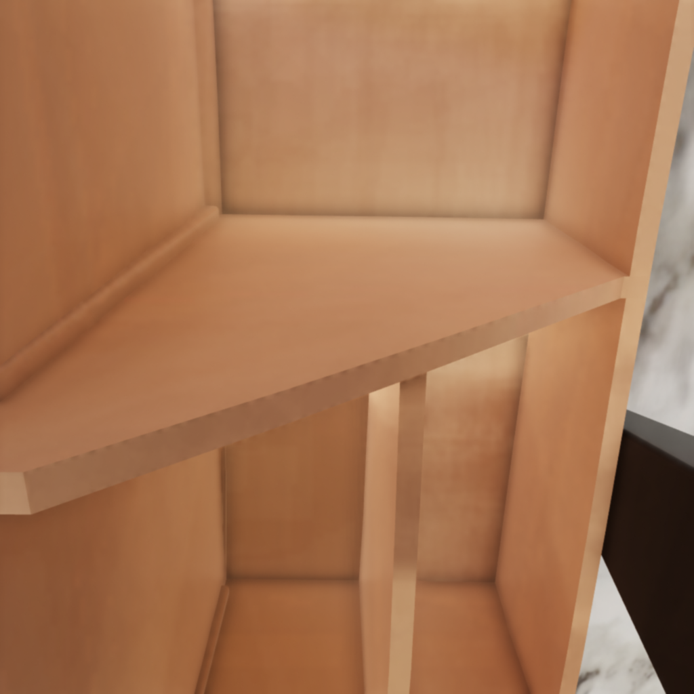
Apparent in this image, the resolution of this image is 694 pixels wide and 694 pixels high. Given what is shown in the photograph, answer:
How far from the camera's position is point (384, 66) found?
0.110 meters

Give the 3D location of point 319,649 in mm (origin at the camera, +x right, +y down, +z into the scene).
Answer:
(-5, 58, 128)

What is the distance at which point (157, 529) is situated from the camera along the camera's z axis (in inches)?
3.48

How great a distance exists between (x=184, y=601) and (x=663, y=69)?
0.099m

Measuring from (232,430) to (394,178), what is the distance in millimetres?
81

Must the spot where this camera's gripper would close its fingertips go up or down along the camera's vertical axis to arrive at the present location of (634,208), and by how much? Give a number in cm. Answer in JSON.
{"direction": "up", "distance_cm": 3.0}

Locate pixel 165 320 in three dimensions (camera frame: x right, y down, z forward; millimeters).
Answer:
(-17, -2, 62)

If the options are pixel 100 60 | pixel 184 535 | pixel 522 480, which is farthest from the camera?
pixel 522 480

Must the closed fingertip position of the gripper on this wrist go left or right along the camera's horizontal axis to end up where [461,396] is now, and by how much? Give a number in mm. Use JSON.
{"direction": "right", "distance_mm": 20}

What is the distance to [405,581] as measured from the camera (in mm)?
72

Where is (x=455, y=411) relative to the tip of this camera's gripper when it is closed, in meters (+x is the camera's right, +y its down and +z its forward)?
(0.019, 0.000, 0.022)

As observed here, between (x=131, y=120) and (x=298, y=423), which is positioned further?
(x=298, y=423)

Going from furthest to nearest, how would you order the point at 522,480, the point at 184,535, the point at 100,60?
the point at 522,480 > the point at 184,535 > the point at 100,60

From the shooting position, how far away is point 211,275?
0.078 m

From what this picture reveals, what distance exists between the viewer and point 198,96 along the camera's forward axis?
0.107 m

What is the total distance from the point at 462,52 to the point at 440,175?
0.020 meters

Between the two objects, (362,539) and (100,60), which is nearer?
(100,60)

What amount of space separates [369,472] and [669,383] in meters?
0.069

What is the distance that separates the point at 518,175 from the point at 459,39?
2.4cm

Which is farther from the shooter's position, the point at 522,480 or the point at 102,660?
the point at 522,480

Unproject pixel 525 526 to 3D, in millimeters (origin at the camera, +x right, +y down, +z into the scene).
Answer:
(33, 34, 125)

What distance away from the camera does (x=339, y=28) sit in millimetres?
108

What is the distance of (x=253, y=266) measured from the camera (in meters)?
0.083

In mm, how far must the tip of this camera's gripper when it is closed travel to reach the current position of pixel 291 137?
51

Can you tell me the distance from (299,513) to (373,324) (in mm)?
88

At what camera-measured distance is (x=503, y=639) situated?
13.2 centimetres

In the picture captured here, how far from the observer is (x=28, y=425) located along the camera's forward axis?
0.042m
